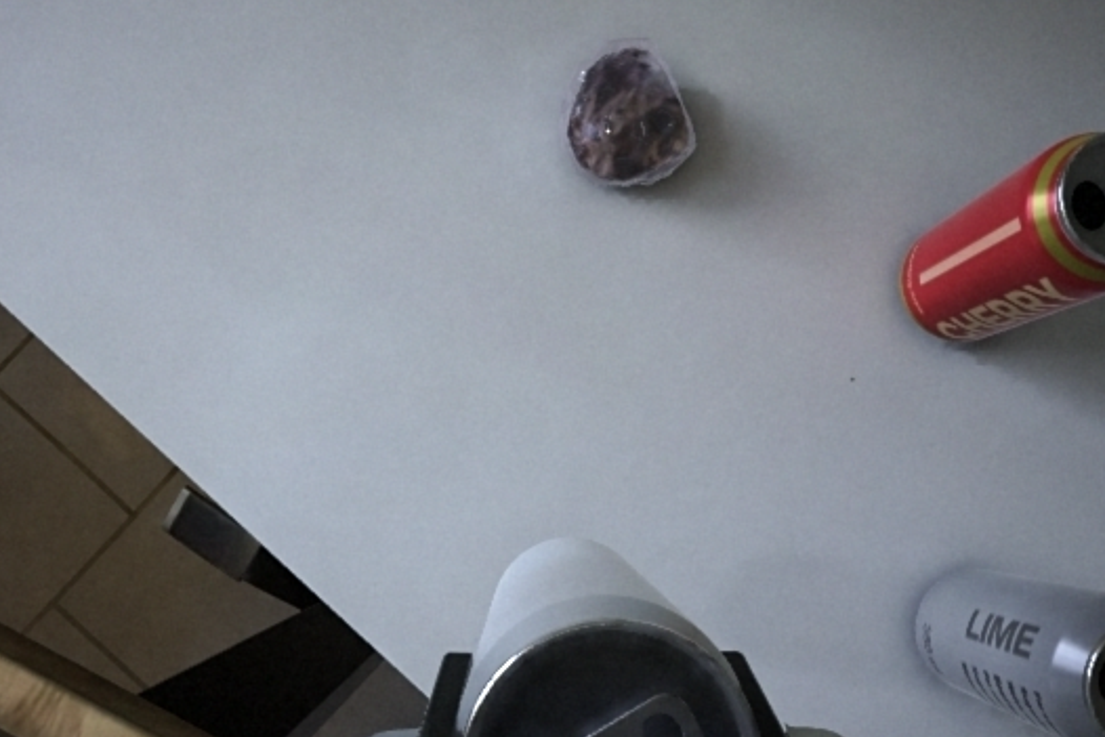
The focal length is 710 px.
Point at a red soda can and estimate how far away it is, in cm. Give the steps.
Location: (1038, 215)
Opposite edges: (1014, 171), (1081, 304)
Size in the image = √((1081 - 1014)² + (304 - 171)²) = 149 px
Actual size ≈ 6.3 cm
Depth = focal length × actual size / size in the image = 710 × 6.3 / 149 = 30.0 cm
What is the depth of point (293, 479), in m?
0.39
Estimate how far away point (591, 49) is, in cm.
40.2
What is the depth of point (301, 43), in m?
0.40
